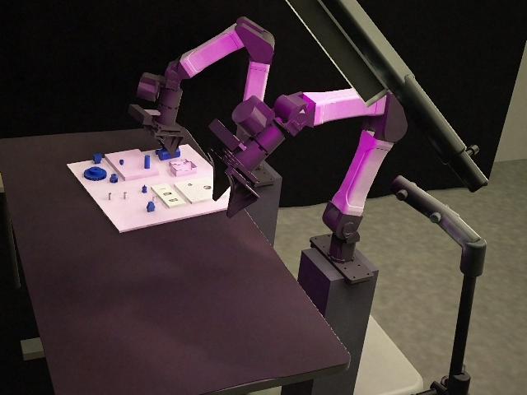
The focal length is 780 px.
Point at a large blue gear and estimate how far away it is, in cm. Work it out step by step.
Location: (93, 174)
Edge pixels: (83, 173), (106, 173)
Size in the image = 106 - 83 = 23 px
True size: about 6.2 cm
Distance from the camera = focal length * true size / size in the image = 780 * 6.2 / 23 = 210.3 cm
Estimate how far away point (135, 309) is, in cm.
169.2
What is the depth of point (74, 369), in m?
1.511
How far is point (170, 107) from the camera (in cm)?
220.1
